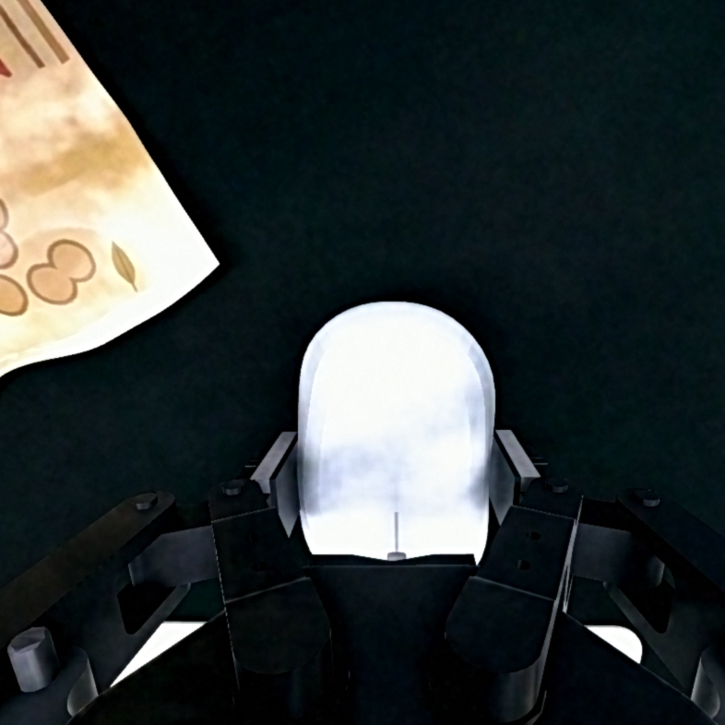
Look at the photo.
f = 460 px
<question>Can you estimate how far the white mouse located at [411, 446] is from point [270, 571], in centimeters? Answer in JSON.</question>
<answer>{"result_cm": 5.8}</answer>
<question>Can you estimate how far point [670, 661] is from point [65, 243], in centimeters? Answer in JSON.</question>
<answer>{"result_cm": 18.6}</answer>
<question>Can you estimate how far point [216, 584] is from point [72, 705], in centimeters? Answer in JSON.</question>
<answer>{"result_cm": 13.1}</answer>
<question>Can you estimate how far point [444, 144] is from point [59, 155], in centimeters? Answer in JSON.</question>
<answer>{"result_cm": 11.3}</answer>
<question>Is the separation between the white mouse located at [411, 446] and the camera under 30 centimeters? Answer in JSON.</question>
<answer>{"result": true}</answer>
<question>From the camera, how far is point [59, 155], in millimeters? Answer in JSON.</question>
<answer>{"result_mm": 146}</answer>
